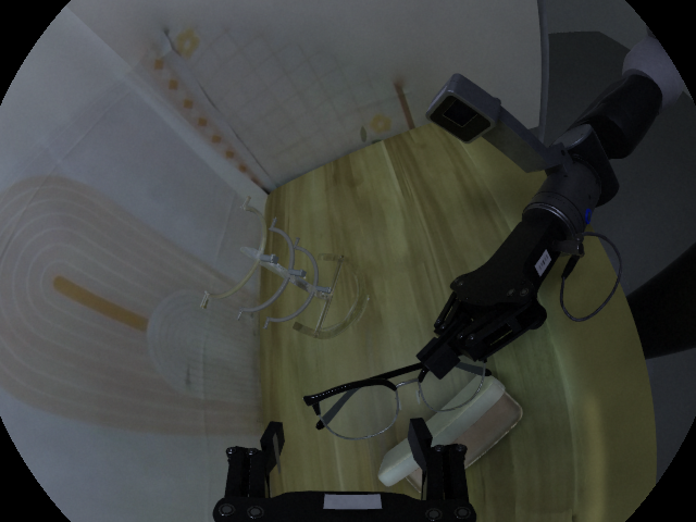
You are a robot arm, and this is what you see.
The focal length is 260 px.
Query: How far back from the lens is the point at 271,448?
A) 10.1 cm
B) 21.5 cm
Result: A
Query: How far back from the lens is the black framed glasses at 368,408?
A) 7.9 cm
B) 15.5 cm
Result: B
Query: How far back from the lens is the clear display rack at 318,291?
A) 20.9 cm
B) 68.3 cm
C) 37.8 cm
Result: C
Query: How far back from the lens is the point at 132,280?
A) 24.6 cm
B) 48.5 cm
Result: A
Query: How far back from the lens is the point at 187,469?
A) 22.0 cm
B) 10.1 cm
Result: A
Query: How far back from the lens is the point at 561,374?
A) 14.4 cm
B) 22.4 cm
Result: B
